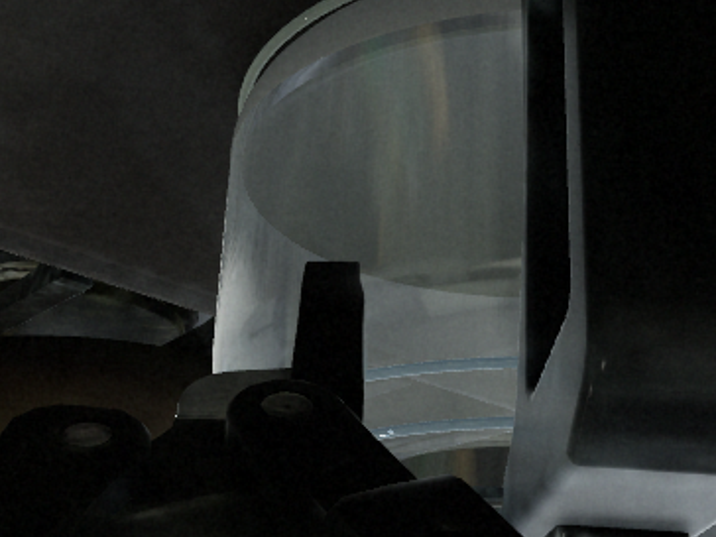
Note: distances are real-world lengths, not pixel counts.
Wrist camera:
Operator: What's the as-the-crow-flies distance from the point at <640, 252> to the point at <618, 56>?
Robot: Roughly 2.6 centimeters in a straight line.
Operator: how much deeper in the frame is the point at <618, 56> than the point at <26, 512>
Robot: 5.1 centimeters behind.
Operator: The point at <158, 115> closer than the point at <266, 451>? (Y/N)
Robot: N.
